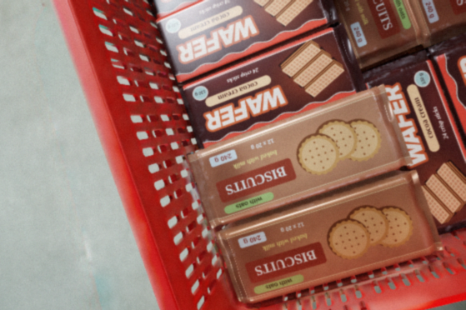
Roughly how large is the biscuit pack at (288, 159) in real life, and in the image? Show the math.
Physical size ≈ 21.4 cm
Opposite edges: (199, 190), (398, 123)
Apparent size = sqrt((398 - 199)^2 + (190 - 123)^2) = 210 px
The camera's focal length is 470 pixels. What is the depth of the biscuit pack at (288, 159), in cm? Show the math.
Distance = focal length * physical size / apparent size = 470 * 21.4 / 210 = 47.9 cm
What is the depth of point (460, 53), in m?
0.530
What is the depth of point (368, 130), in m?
0.470
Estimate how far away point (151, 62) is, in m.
0.517
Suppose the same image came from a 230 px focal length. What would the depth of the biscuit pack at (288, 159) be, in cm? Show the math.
Distance = focal length * physical size / apparent size = 230 * 21.4 / 210 = 23.4 cm
